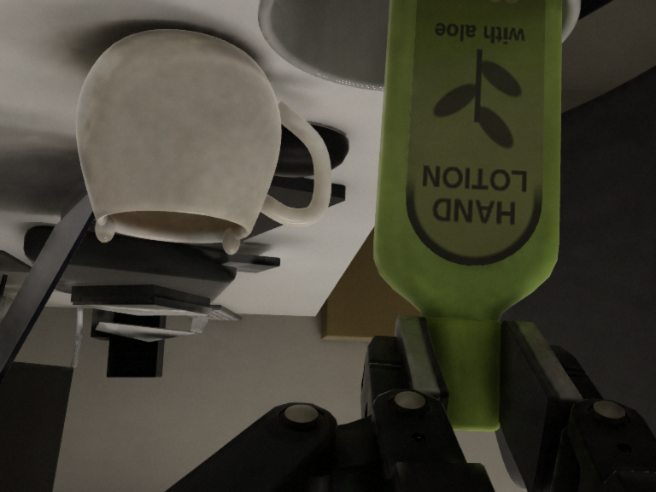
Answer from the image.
In this photo, does the green bottle near <448, 165> lie less than 0.3 m from the point the shot was taken from?
yes
Compute the depth difference, the laptop near <52, 258> minus the surface at <363, 454>. Report lengths in m. Just the number.
0.528
Can you tell how far the cream round mug near <216, 125> is from the camera, in m? Just the number.
0.373
